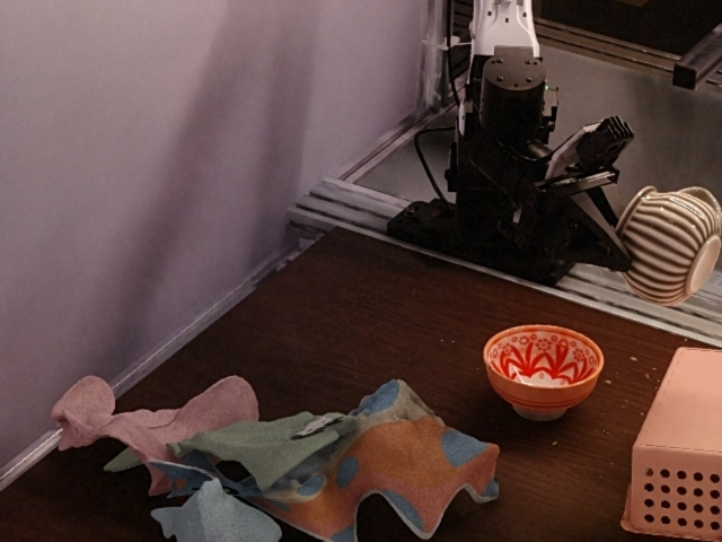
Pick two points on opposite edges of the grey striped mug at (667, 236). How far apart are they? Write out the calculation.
True size ~ 10.1 cm
Endpoints: (656, 303), (675, 192)
Size in pixels = sqrt((675 - 656)**2 + (303 - 192)**2) = 113 px
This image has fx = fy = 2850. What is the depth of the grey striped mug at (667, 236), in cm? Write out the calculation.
Distance = focal length * true size / size in pixels = 2850 * 10.1 / 113 = 254.7 cm
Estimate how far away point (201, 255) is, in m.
2.95
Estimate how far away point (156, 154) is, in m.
2.81
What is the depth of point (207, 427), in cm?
266.4
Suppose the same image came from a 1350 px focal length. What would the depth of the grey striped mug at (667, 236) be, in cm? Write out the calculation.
Distance = focal length * true size / size in pixels = 1350 * 10.1 / 113 = 120.7 cm
